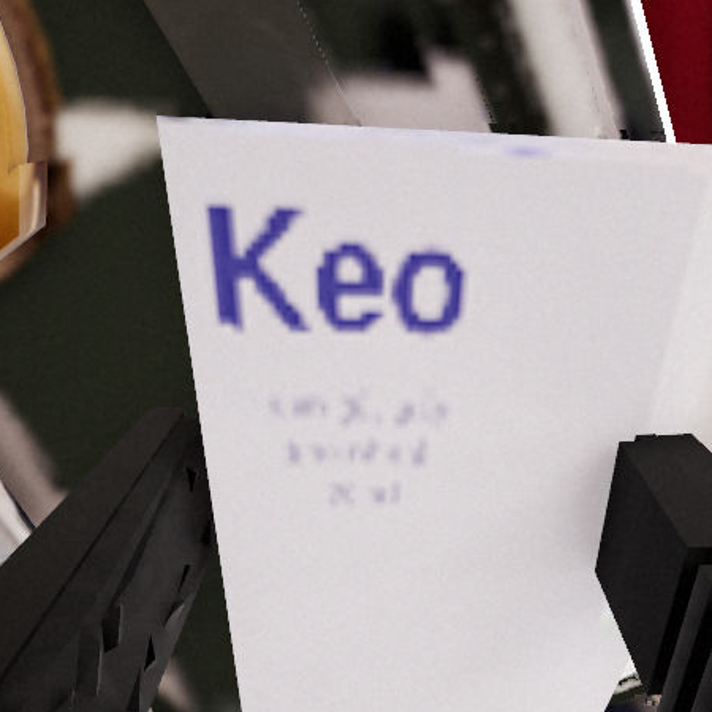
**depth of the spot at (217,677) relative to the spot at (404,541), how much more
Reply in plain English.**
It's 0.10 metres deeper.

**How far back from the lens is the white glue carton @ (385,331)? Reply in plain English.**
0.05 metres, roughly.

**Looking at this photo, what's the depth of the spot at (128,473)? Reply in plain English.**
Looks like 0.06 metres.

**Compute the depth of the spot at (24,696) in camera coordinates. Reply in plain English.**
Roughly 0.03 metres from the viewpoint.

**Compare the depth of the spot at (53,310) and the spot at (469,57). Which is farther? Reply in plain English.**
The more distant is the spot at (53,310).

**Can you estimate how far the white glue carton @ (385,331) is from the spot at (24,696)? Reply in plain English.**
It comes to 0.04 metres.

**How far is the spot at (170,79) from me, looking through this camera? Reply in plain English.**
0.10 metres, roughly.

